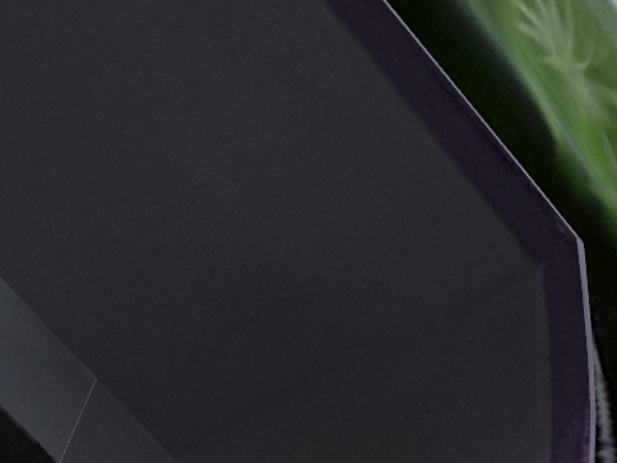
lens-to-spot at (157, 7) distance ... 550 mm
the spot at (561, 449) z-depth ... 511 mm
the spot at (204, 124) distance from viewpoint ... 564 mm
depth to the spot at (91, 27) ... 554 mm
